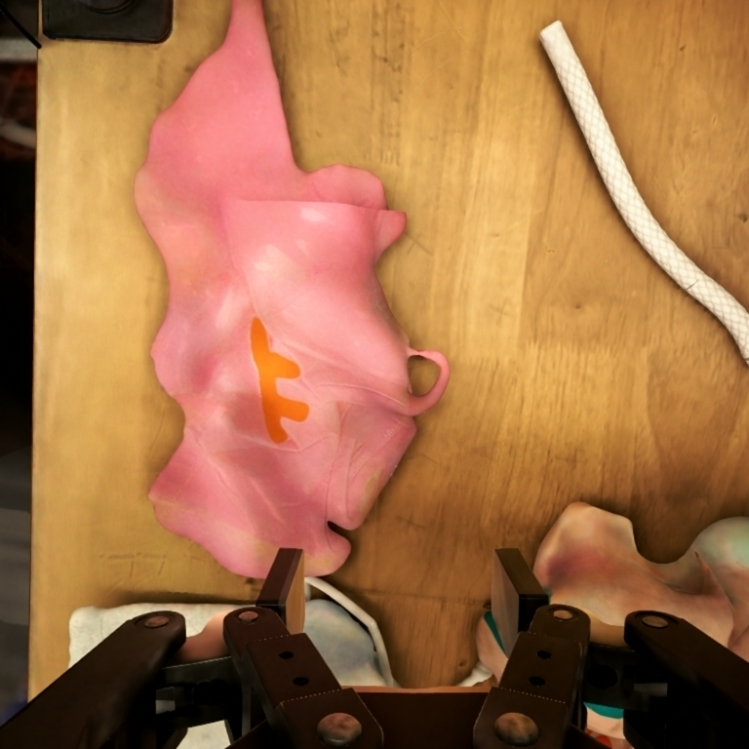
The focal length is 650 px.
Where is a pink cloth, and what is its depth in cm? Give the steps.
Position in the image: (230, 206)
Opposite edges: (281, 98), (306, 577)
Size in the image = sqrt((306 - 281)**2 + (577 - 98)**2) = 480 px
Physical size ~ 27.6 cm
Distance from the camera = focal length * physical size / size in the image = 650 * 27.6 / 480 = 37.4 cm
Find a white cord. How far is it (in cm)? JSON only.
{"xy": [307, 589], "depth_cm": 40.8}
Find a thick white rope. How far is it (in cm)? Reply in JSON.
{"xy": [659, 240], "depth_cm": 36.2}
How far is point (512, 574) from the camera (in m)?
0.166
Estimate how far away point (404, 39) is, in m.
0.372
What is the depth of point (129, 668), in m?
0.119
